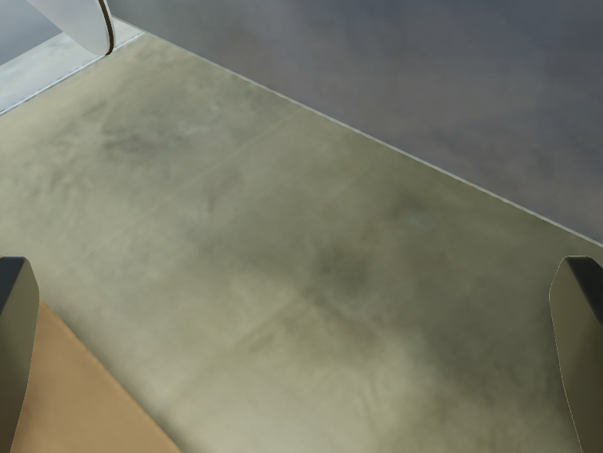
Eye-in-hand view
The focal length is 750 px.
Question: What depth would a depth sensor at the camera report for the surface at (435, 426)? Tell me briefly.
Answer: I'd estimate 5.9 inches.

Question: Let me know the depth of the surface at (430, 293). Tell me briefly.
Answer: Roughly 6.6 inches.

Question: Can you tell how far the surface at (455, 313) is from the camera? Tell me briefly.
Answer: Maybe 6.4 inches.

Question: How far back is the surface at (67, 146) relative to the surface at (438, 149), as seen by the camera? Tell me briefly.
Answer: Depth difference is 3.8 inches.

